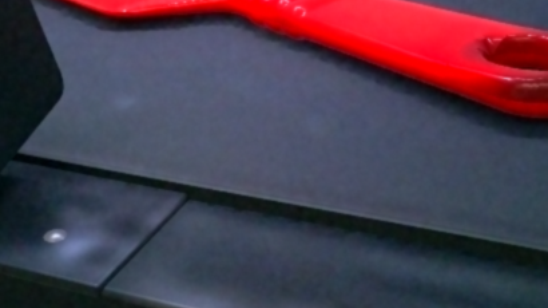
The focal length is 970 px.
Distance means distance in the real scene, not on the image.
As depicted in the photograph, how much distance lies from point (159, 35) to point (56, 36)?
0.074ft

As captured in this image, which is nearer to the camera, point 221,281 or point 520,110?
point 221,281

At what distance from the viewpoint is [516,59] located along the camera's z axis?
0.174 meters

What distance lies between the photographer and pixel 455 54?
0.167 metres

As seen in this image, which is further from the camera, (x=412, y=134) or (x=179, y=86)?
(x=179, y=86)

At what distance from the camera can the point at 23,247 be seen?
0.134 metres

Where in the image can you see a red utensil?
(382, 36)

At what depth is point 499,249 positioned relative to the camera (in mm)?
127

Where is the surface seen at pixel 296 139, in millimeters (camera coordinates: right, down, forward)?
(4, -2, 158)

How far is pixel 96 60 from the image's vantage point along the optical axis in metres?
0.192

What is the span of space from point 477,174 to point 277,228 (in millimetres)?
32

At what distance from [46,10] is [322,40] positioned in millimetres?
72

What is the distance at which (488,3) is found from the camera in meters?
0.209

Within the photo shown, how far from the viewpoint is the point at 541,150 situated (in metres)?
0.150

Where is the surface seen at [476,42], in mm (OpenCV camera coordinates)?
(36, -20, 171)

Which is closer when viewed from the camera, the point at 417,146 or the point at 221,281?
the point at 221,281

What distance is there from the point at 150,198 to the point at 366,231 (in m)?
0.033

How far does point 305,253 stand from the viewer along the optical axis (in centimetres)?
13.1
